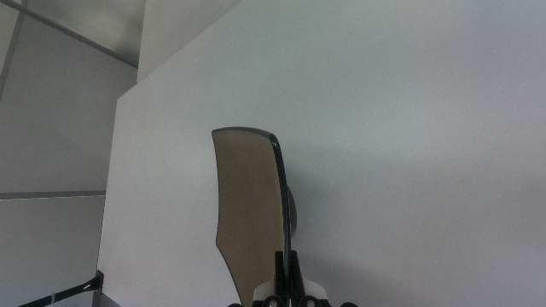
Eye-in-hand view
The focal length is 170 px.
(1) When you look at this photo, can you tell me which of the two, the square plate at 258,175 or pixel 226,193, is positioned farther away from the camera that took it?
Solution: pixel 226,193
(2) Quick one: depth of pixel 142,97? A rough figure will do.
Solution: 0.65 metres
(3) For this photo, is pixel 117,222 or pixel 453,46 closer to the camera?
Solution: pixel 453,46
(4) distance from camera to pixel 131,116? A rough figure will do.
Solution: 0.69 metres
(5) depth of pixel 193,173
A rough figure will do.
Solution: 0.43 metres
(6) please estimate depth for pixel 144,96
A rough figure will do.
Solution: 0.65 metres
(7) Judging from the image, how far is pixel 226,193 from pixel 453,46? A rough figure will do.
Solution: 0.36 metres
